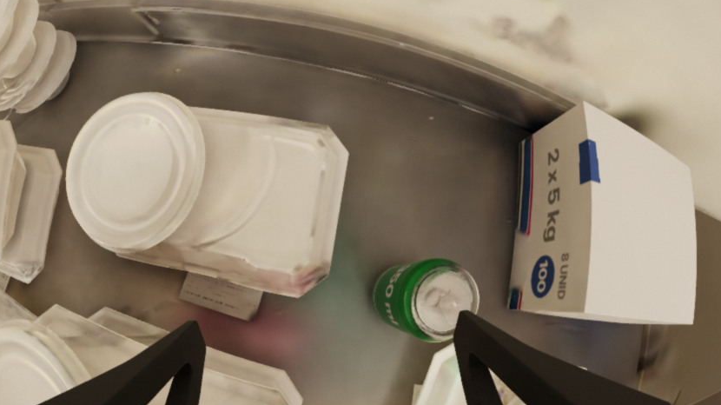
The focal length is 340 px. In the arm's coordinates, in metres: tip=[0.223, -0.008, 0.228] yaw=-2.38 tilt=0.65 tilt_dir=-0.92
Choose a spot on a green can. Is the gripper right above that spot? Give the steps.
Green can: pixel (439, 295)
Spot straight below the gripper: (311, 300)
Error right in the picture ~ 0.090 m
Error up in the picture ~ 0.003 m
Picture right, in the arm's axes = (cos(yaw), sin(yaw)) = (cos(-2.38), sin(-2.38)) = (-0.724, -0.690)
Picture up, in the arm's axes = (-sin(yaw), cos(yaw)) = (0.690, -0.724)
Move = error right * picture right + error up * picture up = 0.090 * (-0.724, -0.690) + 0.003 * (0.690, -0.724) = (-0.063, -0.064) m
Target = tip + move = (0.223, -0.008) + (-0.063, -0.064) = (0.160, -0.072) m
Distance to move = sqrt((-0.063)**2 + (-0.064)**2) = 0.090 m
Lined up (within 0.02 m)? 0.090 >= 0.02, so no
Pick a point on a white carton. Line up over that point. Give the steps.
White carton: pixel (642, 269)
Spot straight below the gripper: (311, 300)
Error right in the picture ~ 0.330 m
Error up in the picture ~ -0.003 m
Picture right, in the arm's axes = (cos(yaw), sin(yaw)) = (cos(-2.38), sin(-2.38)) = (-0.724, -0.690)
Picture up, in the arm's axes = (-sin(yaw), cos(yaw)) = (0.690, -0.724)
Move = error right * picture right + error up * picture up = 0.330 * (-0.724, -0.690) + (-0.003) * (0.690, -0.724) = (-0.241, -0.226) m
Target = tip + move = (0.223, -0.008) + (-0.241, -0.226) = (-0.018, -0.234) m
Distance to move = sqrt((-0.241)**2 + (-0.226)**2) = 0.330 m
Lined up before moving (within 0.02 m)? 0.330 >= 0.02, so no
